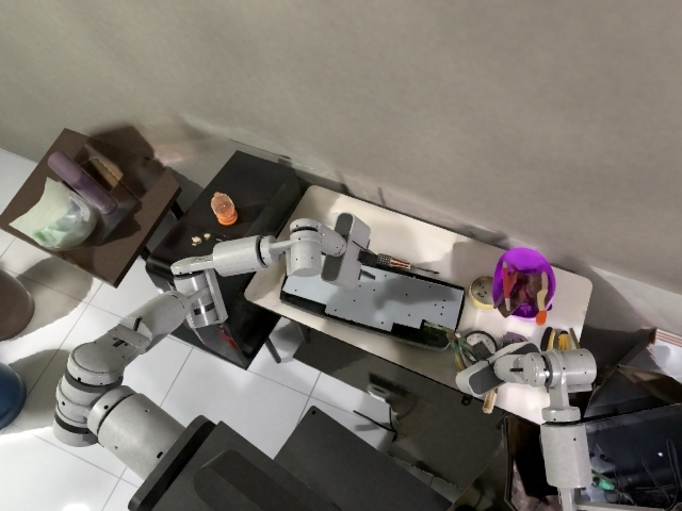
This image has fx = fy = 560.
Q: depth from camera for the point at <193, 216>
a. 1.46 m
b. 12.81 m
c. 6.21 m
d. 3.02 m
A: a.
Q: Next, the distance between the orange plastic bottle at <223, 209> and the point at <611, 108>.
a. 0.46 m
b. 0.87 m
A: b.
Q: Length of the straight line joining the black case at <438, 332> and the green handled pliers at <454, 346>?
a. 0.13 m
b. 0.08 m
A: b.
